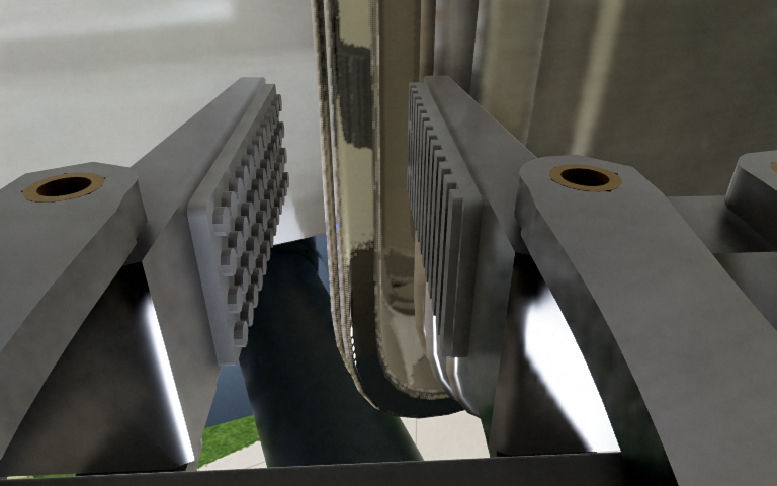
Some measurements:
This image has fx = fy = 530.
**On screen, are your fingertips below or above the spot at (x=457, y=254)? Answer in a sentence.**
The fingertips appear above the spot at (x=457, y=254) in the photo.

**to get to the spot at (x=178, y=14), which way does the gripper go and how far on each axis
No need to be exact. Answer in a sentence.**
You'd move 6 cm to the left, 1 cm up and 10 cm forward.

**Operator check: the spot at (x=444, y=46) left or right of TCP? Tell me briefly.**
Right, as far as I can tell.

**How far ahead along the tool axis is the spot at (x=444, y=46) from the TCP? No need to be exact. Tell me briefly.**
Close to 1 cm.

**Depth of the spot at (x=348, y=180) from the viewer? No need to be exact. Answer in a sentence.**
The spot at (x=348, y=180) sits about 12 cm away.

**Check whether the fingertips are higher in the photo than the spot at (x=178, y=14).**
No.

